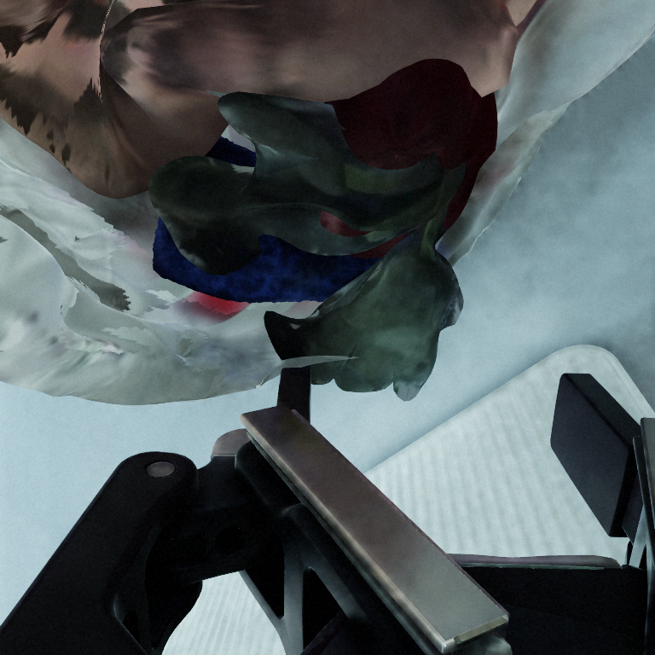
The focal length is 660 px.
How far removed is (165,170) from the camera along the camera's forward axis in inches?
8.04

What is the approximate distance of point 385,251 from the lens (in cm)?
22.9

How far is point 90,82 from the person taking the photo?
0.653 feet

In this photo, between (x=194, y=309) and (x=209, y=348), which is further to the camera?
(x=194, y=309)

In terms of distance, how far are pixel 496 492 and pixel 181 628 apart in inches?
7.00

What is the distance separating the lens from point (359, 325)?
0.759 feet

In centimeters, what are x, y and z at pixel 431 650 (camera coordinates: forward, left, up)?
(7.2, -1.1, -3.5)

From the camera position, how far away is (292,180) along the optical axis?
20.9 centimetres

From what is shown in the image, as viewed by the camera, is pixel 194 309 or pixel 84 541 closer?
pixel 84 541

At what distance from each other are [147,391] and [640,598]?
0.159 meters

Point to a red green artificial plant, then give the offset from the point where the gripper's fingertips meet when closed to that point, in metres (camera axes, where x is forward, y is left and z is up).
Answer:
[401,177], offset (0.038, 0.003, 0.065)

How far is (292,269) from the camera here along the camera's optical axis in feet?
0.879

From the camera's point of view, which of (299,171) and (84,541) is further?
(299,171)

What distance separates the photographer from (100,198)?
302mm

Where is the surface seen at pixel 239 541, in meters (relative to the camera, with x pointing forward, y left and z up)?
(0.119, 0.016, -0.039)

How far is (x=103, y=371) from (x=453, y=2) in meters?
0.160

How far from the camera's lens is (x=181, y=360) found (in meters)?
0.224
